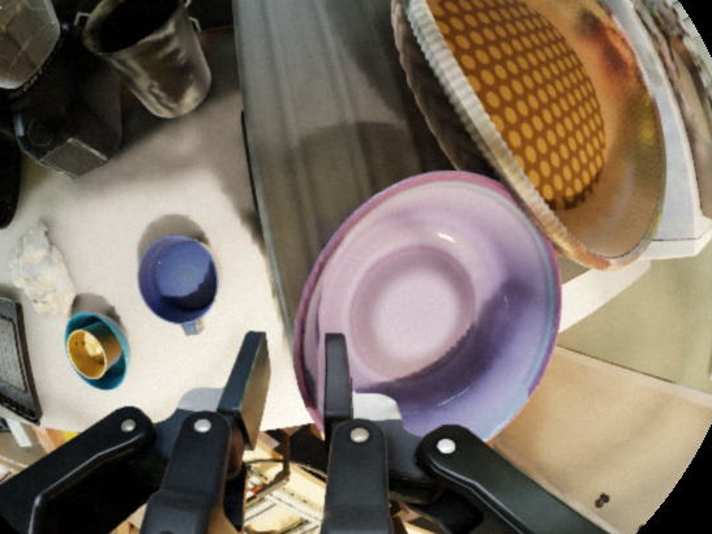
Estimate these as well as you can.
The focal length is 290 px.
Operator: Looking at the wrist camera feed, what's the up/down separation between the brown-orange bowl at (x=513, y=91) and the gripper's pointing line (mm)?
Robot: up: 113
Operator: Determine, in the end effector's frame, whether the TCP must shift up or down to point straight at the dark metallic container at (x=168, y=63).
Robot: up
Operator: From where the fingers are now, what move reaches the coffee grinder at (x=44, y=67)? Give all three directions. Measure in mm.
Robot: left: 314, up: 202, forward: 153
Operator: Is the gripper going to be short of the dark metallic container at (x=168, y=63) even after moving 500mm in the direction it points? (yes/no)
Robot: No.
